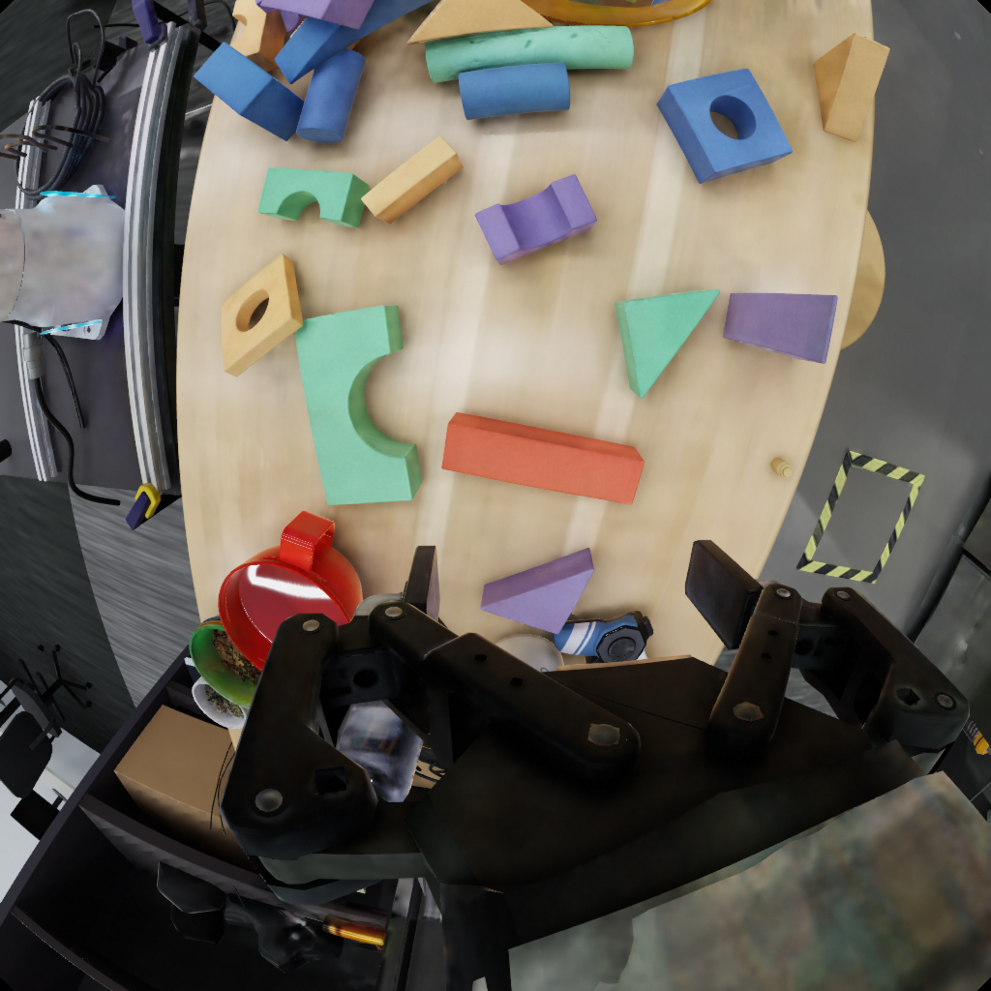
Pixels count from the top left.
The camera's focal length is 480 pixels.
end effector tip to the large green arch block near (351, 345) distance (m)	0.243
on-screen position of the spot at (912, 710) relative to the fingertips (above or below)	below
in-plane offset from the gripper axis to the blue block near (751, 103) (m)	right by 0.172 / up by 0.272
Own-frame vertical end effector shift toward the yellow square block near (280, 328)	up
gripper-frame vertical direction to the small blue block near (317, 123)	up
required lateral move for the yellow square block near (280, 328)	left
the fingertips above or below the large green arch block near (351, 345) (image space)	below
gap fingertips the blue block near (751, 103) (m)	0.355
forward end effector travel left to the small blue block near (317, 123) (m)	0.189
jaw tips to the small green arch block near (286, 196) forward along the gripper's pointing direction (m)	0.197
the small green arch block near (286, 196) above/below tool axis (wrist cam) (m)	up by 0.194
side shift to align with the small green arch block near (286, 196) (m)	left by 0.170
